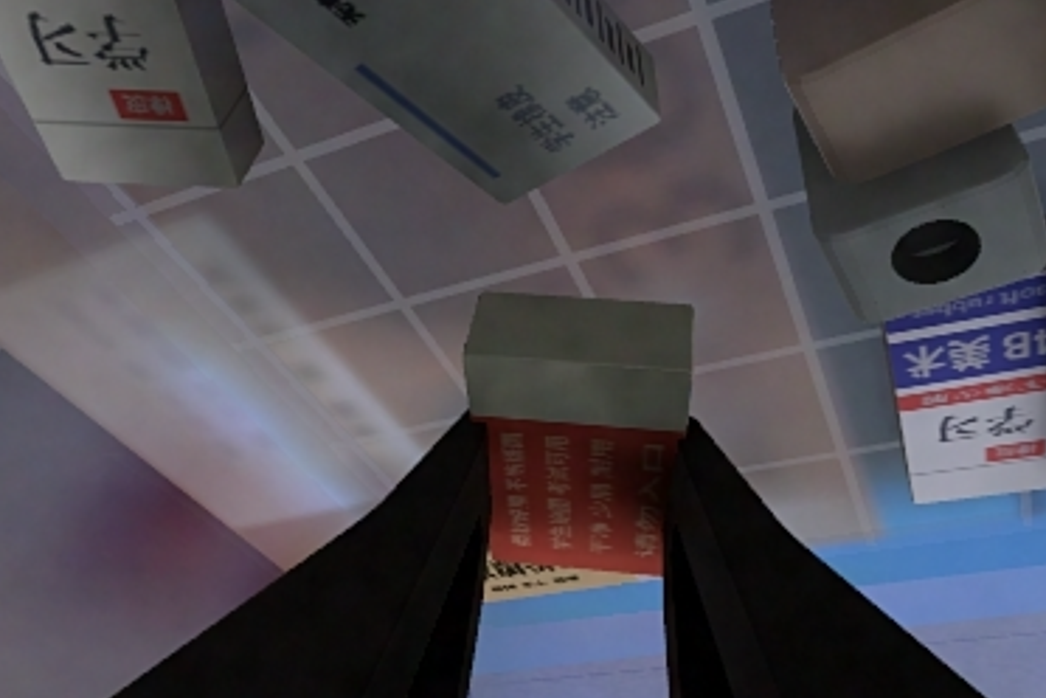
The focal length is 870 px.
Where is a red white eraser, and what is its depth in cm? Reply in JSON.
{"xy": [541, 375], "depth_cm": 10.2}
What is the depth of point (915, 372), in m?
0.123
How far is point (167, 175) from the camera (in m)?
0.109
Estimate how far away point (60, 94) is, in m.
0.102
